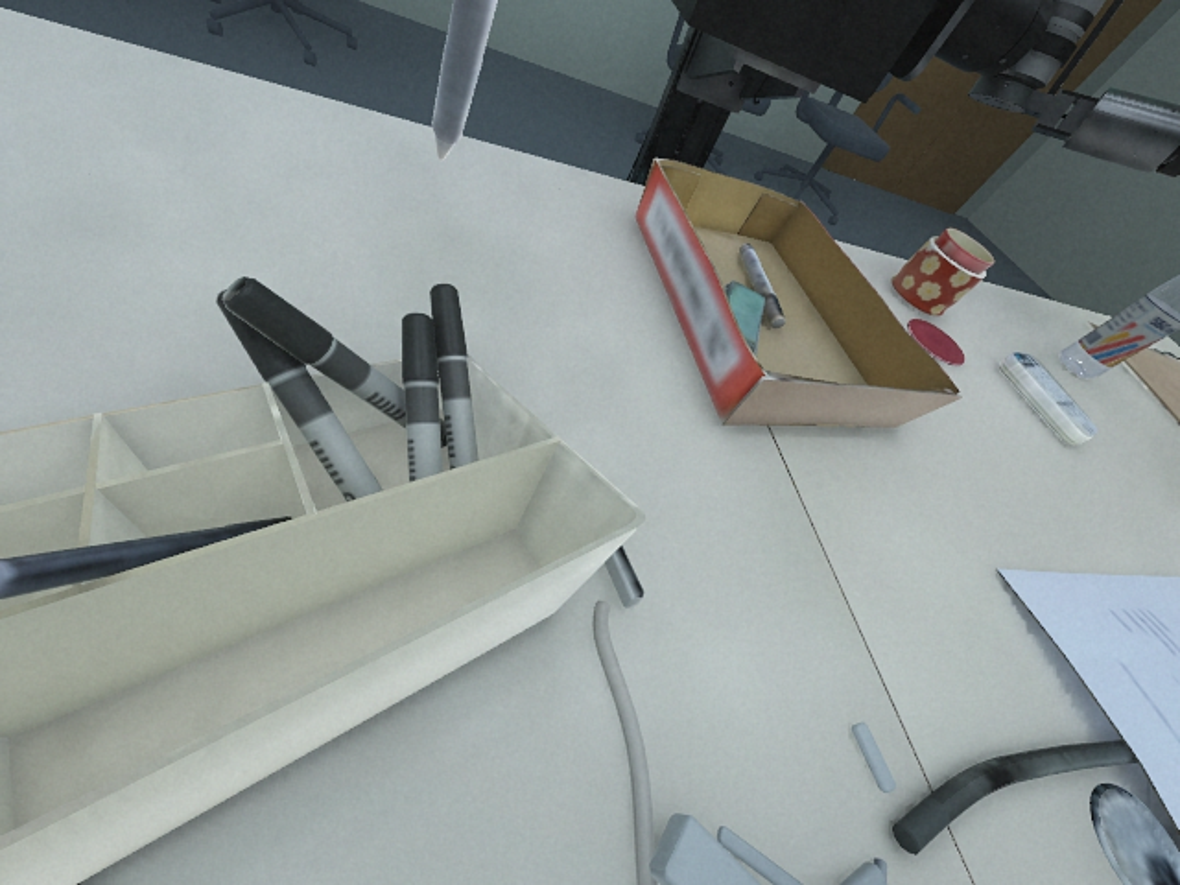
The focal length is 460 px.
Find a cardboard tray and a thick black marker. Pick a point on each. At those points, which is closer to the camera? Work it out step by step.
Cardboard tray: pixel (849, 354), depth ~ 54.7 cm
Thick black marker: pixel (273, 312), depth ~ 20.1 cm
Depths: 20.1 < 54.7
Answer: thick black marker
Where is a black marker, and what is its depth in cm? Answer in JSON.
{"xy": [273, 373], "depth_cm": 21.8}
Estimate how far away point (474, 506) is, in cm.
22.7
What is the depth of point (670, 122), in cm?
100.0
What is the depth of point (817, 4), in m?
0.644
